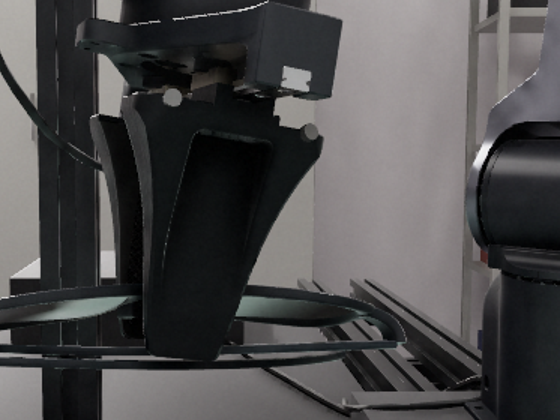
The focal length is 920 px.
Is the spot at pixel x=137, y=290 at a shallower depth than the spot at pixel x=72, y=125?

Yes

Which is closer: the spot at pixel x=224, y=39, the spot at pixel x=60, y=98?

The spot at pixel x=224, y=39

Now find how far the spot at pixel x=240, y=59 is from the spot at pixel x=60, y=98. In centimetres, please.

27.1 cm

What distance is the spot at pixel x=240, y=59 from the camera at in centimetres?

24.6 cm

How far does the spot at pixel x=72, y=125 sit from the spot at pixel x=137, y=290 in centimetres?

25.1 cm

what depth is the spot at pixel x=267, y=105 at
In centimetres, please.

25.0 cm

Camera distance of the spot at pixel x=204, y=365 in centimetres?

27.8 cm

